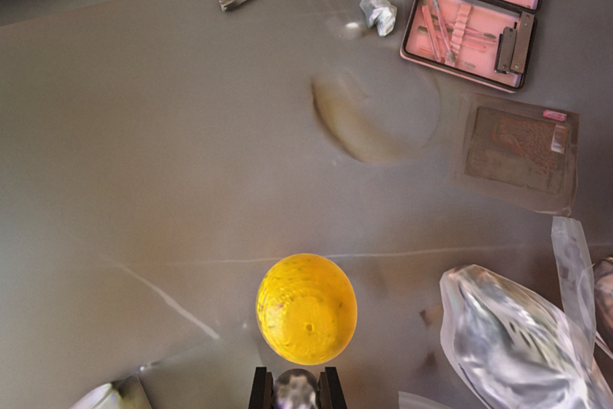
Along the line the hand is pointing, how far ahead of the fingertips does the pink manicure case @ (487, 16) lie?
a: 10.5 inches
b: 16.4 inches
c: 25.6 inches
a: 10.5 inches
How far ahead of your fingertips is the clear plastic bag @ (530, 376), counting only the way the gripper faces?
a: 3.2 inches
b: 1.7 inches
a: 3.2 inches
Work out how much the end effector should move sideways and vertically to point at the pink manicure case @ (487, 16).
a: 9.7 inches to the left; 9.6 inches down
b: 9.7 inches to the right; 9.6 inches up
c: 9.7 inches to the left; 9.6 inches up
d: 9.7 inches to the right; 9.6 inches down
b: 9.7 inches to the right; 9.6 inches up
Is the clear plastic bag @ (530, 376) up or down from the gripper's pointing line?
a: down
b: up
a: down
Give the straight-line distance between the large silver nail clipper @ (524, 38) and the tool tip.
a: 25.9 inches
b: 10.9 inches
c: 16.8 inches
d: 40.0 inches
c: 16.8 inches
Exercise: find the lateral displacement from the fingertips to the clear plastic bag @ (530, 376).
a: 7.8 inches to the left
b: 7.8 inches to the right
b: 7.8 inches to the right
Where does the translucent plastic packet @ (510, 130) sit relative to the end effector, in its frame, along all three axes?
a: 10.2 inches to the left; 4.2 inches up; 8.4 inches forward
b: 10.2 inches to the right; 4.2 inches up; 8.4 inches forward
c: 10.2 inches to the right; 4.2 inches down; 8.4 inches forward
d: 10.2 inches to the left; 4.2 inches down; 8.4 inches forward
b: 10.2 inches to the right; 4.2 inches up; 8.4 inches forward
